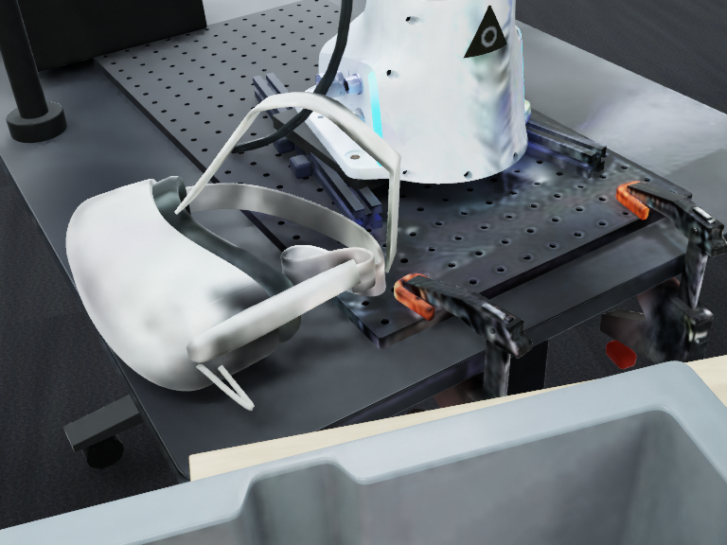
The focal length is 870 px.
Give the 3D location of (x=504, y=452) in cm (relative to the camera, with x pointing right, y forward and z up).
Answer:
(4.2, 26.3, -5.4)

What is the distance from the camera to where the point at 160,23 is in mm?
1019

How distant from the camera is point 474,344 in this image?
59.1 centimetres

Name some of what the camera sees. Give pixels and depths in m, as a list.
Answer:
- headset (146, 237): 0.554 m

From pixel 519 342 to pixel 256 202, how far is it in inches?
9.95

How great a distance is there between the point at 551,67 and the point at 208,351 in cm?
58.1

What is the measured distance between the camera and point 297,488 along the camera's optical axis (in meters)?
0.263

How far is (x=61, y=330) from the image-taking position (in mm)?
1979

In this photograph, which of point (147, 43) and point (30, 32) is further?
point (147, 43)

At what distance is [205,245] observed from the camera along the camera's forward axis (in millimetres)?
552

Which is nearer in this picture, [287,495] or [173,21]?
[287,495]

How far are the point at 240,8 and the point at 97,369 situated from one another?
3.295ft

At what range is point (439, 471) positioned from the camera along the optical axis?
10.22 inches

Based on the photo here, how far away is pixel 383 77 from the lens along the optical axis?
0.652 metres

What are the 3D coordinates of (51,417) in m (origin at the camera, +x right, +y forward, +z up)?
(-0.629, 1.757, -0.293)

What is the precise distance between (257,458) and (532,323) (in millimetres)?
224

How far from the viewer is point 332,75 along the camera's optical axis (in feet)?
2.234

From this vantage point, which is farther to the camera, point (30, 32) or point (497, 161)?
point (30, 32)
